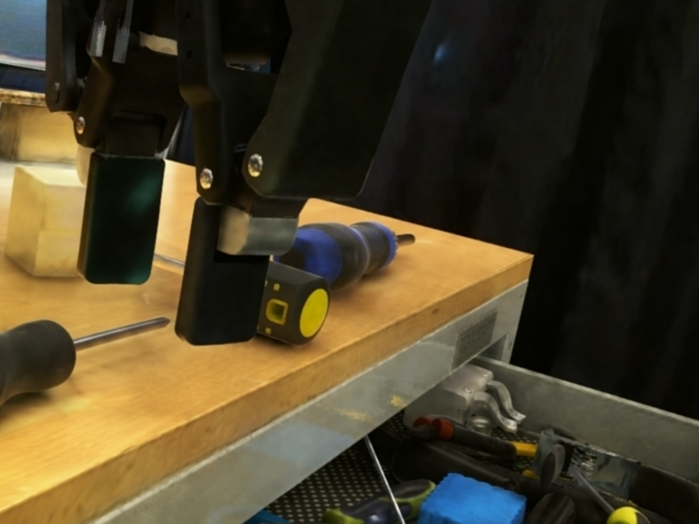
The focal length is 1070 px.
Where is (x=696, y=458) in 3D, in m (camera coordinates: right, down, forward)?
(0.238, 0.135, 0.736)

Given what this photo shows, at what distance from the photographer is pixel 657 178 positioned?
143.2cm

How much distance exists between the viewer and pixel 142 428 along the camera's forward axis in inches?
13.68

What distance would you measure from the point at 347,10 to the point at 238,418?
20.8cm

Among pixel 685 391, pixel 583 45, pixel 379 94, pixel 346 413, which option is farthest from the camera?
pixel 685 391

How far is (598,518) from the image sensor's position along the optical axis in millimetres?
615

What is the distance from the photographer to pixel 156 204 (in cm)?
31.7

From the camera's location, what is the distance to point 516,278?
783mm

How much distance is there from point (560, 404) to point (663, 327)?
0.772 meters

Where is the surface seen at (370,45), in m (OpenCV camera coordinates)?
(0.005, -0.047, 0.234)

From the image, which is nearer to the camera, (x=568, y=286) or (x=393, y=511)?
(x=393, y=511)

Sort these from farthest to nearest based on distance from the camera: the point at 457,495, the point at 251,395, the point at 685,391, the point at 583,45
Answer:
the point at 685,391 > the point at 583,45 > the point at 457,495 > the point at 251,395

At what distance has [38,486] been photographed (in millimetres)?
294

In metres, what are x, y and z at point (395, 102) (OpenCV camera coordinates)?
(0.057, -0.199, 1.344)

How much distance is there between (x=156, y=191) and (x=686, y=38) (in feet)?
4.000

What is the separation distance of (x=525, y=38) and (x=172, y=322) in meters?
1.008

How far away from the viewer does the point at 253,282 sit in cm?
27.6

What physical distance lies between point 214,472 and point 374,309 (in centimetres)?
19.3

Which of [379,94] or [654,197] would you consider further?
[654,197]

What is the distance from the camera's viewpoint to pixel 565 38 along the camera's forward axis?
1371 millimetres

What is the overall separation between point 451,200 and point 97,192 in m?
1.113

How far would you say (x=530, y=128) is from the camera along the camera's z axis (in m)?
1.408

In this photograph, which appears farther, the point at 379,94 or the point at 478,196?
the point at 478,196
